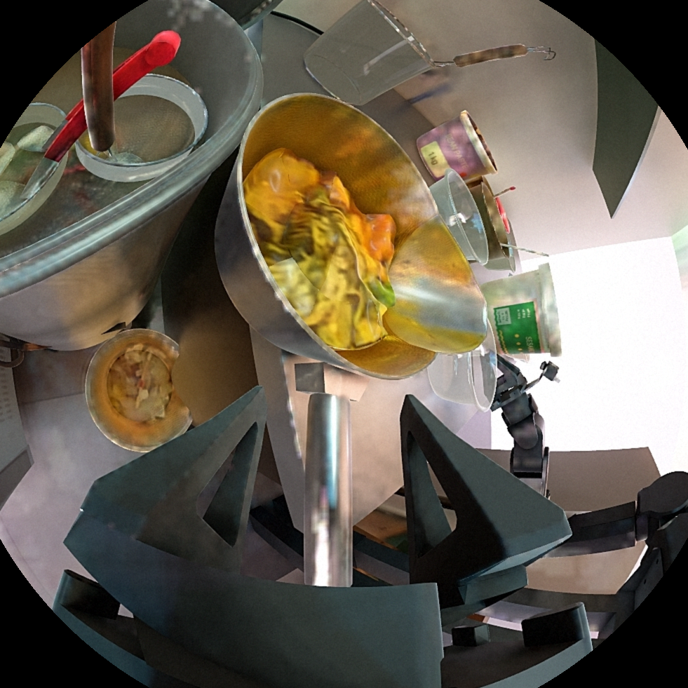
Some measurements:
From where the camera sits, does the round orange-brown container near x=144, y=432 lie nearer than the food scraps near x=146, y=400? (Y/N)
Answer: Y
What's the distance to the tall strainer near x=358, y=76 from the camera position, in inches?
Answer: Approx. 9.5 inches
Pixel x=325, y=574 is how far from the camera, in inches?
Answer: Approx. 4.1 inches
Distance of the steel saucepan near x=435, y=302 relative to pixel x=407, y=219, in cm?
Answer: Approx. 9.4 centimetres
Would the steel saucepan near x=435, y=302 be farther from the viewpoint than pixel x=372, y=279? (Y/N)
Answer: Y
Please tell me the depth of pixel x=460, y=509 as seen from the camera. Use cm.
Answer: Approx. 5.1 centimetres
